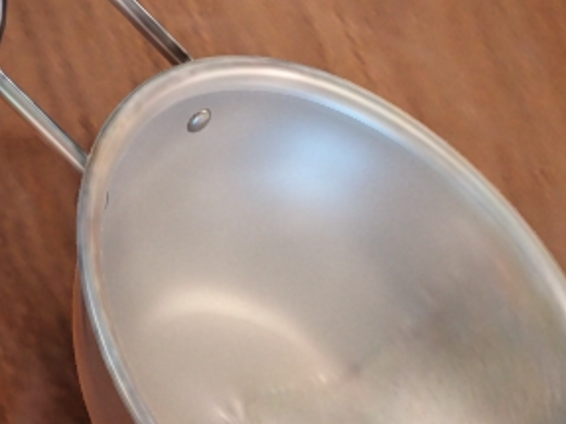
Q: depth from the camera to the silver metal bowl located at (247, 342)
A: ~55.8 centimetres.
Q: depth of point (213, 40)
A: ~59.3 centimetres.
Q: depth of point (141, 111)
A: ~52.7 centimetres.
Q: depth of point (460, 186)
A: ~56.5 centimetres.
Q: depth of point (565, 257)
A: ~61.6 centimetres.
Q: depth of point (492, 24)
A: ~63.9 centimetres.
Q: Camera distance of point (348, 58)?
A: ~61.1 centimetres.
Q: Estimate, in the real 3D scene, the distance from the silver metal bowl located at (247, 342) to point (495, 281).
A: ~4.0 centimetres.
